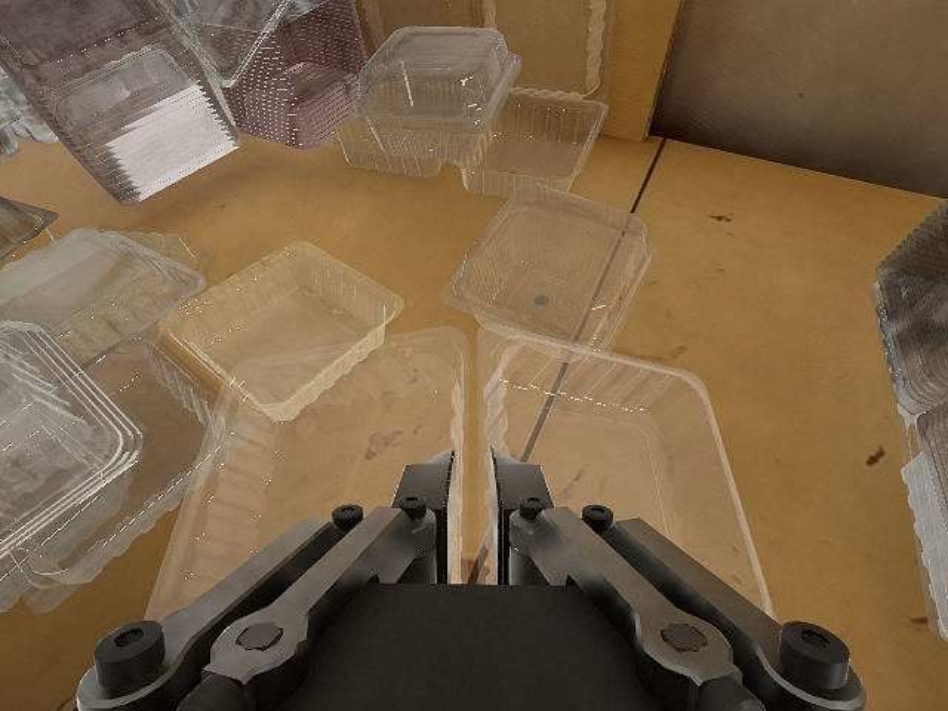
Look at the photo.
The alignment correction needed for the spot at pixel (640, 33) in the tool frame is 12.3 cm right and 23.9 cm up.
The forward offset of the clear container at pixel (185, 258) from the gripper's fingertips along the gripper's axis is 17.9 cm.
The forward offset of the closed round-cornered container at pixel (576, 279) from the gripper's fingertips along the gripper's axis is 9.1 cm.
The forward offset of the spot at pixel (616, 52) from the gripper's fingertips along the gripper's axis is 24.0 cm.
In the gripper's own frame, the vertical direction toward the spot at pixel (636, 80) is up.
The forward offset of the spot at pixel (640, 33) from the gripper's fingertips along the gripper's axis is 22.4 cm.
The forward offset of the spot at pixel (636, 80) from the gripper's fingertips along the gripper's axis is 24.6 cm.
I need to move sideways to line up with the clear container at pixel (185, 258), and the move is 20.1 cm left.
